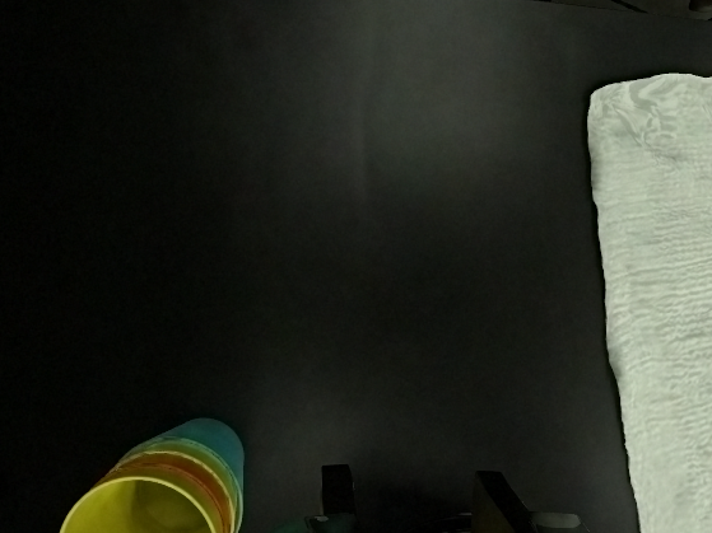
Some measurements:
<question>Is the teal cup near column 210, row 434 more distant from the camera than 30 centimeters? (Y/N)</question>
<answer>Y</answer>
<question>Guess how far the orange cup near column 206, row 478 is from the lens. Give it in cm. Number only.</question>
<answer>31.9</answer>
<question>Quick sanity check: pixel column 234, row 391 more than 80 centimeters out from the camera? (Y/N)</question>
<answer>N</answer>
